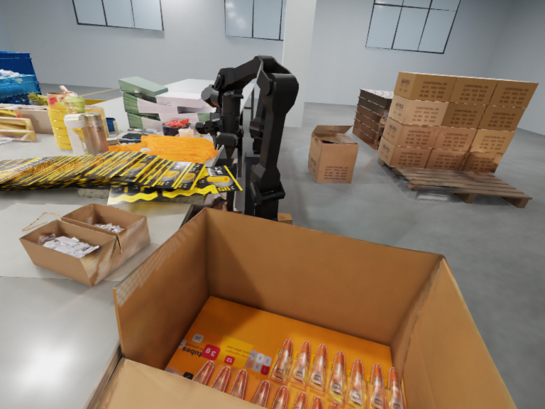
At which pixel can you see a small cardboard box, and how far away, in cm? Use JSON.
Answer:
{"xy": [126, 246], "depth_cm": 61.4}

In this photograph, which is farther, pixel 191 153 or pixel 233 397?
pixel 191 153

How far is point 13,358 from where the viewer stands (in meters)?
0.417

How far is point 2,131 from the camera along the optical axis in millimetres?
1264

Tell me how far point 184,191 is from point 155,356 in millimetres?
470

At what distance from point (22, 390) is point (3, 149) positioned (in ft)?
4.117

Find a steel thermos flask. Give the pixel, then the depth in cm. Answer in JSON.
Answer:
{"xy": [98, 148], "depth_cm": 111.2}

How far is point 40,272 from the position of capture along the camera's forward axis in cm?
57.5

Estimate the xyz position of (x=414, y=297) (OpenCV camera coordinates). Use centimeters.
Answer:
(30.5, 20.0, 58.6)

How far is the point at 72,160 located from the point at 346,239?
0.976 metres

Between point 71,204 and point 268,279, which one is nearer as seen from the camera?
point 268,279

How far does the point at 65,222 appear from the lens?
24.16 inches

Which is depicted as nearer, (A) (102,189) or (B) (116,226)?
(B) (116,226)

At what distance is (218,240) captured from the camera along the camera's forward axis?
0.674 metres

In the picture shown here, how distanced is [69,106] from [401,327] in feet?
4.398

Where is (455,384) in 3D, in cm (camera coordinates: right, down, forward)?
(26.4, 25.9, 39.1)

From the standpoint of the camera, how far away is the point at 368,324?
2.141 ft

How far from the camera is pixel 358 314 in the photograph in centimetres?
64.7

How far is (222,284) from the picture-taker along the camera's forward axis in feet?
2.410
